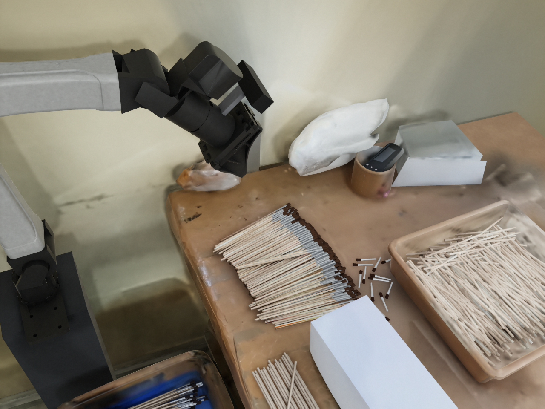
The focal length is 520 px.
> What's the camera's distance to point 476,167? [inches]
around 46.1 in
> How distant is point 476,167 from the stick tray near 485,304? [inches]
around 14.2 in
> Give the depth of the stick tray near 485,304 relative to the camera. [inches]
around 37.0 in
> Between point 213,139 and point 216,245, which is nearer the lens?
point 213,139
